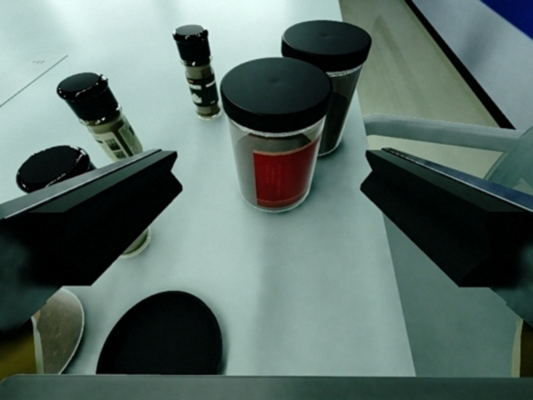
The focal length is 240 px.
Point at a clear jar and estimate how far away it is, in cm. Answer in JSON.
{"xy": [276, 162], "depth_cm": 18.9}
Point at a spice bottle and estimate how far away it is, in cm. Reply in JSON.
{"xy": [208, 111], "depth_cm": 33.5}
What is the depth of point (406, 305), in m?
0.436
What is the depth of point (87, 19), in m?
0.597
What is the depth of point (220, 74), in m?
0.427
